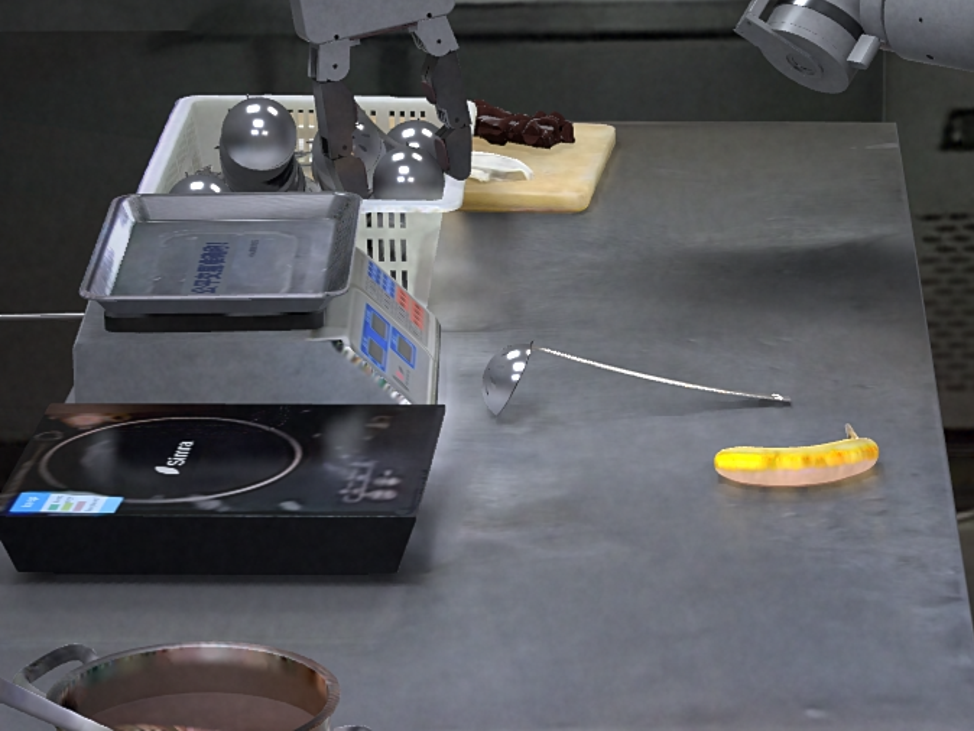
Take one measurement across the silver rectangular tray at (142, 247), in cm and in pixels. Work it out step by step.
Actual span ≈ 23.8 cm
Edges: (92, 252), (354, 252)
Span in pixels = 354 − 92 = 262 px
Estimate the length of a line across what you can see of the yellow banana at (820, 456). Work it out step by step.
Actual span ≈ 13.8 cm
Edges: (725, 476), (877, 445)
Span in pixels = √((877 − 725)² + (476 − 445)²) = 155 px
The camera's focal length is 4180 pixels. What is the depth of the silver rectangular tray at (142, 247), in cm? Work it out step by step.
Distance = focal length × actual span ÷ span in pixels = 4180 × 23.8 ÷ 262 = 379.7 cm
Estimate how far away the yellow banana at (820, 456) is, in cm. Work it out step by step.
Distance = focal length × actual span ÷ span in pixels = 4180 × 13.8 ÷ 155 = 372.2 cm
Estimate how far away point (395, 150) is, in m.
4.094
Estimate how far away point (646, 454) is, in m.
3.699
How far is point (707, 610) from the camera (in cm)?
333.7
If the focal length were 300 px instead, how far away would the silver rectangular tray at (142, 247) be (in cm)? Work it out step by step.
Distance = focal length × actual span ÷ span in pixels = 300 × 23.8 ÷ 262 = 27.3 cm
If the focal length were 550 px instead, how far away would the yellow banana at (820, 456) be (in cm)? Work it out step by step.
Distance = focal length × actual span ÷ span in pixels = 550 × 13.8 ÷ 155 = 49.0 cm
